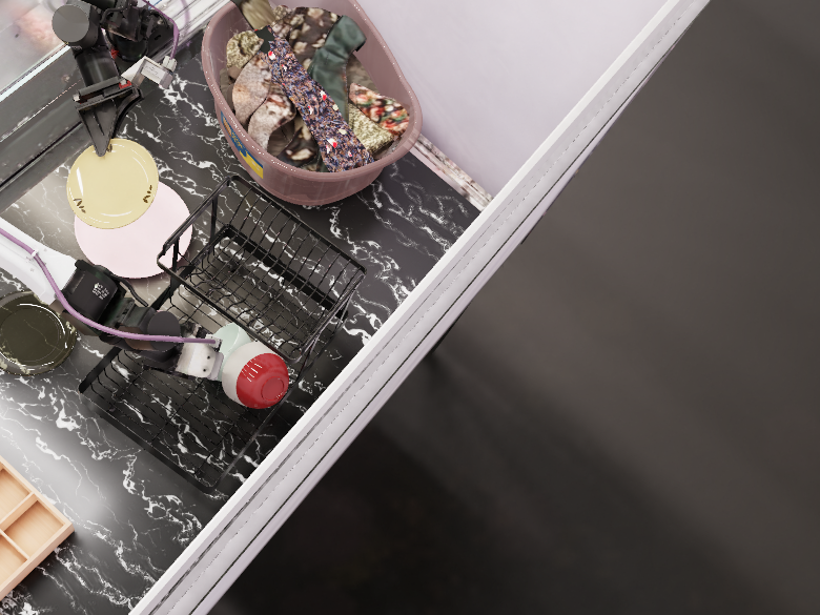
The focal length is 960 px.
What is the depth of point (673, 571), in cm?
256.3
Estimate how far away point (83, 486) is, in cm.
156.5
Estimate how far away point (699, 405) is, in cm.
274.6
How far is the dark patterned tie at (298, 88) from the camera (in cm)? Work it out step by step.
Real size ≈ 32.2 cm
Opposite edges: (257, 29), (353, 166)
Size in the image = sqrt((353 - 257)^2 + (166 - 29)^2) = 167 px
Distance from the camera = focal length * real size / size in the image = 960 * 32.2 / 167 = 185.1 cm
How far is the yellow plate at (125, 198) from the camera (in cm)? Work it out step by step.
Real size ≈ 15.5 cm
Opposite edges: (67, 183), (158, 183)
Size in the image = 158 - 67 = 91 px
Distance from the camera = focal length * real size / size in the image = 960 * 15.5 / 91 = 163.5 cm
